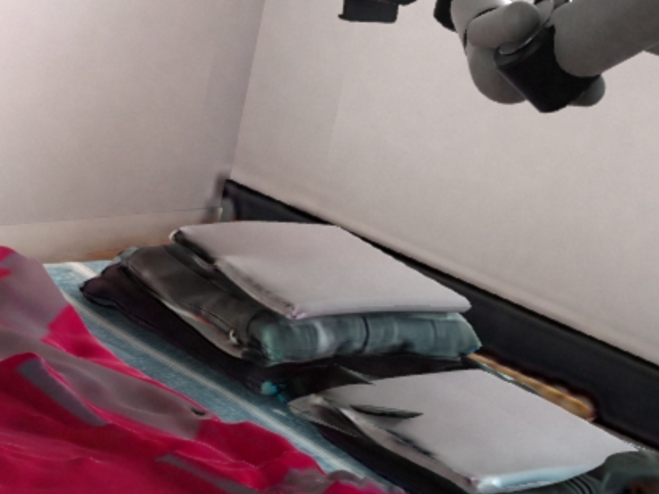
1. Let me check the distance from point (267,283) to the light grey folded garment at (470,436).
29 cm.
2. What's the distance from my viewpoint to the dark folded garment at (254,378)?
339 cm.
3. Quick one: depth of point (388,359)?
348 cm.
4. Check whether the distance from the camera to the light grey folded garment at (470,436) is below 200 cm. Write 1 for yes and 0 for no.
0
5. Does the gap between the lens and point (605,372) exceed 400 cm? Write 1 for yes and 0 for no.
1
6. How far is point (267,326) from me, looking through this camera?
339 cm.
